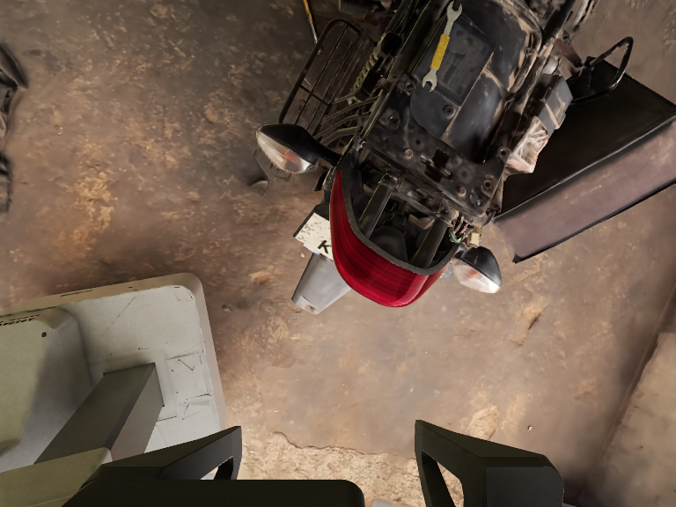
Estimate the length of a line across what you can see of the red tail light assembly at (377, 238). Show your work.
True size ≈ 17.3 cm
Edge pixels: (330, 200), (432, 283)
Size in pixels = √((432 - 330)² + (283 - 200)²) = 132 px
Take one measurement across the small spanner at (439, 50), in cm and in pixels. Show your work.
True size ≈ 10.3 cm
Edge pixels: (429, 81), (453, 10)
Size in pixels = √((453 - 429)² + (81 - 10)²) = 75 px
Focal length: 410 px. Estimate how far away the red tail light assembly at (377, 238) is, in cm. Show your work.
Depth = focal length × true size / size in pixels = 410 × 17.3 / 132 = 53.7 cm
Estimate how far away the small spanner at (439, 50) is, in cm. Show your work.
Depth = focal length × true size / size in pixels = 410 × 10.3 / 75 = 56.3 cm
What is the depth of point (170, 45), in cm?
120.8
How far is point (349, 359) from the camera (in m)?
1.440
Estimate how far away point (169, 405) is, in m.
1.071
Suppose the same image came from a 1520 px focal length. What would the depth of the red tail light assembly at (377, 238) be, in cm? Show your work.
Depth = focal length × true size / size in pixels = 1520 × 17.3 / 132 = 199.2 cm
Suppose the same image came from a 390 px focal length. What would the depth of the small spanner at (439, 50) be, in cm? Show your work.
Depth = focal length × true size / size in pixels = 390 × 10.3 / 75 = 53.6 cm
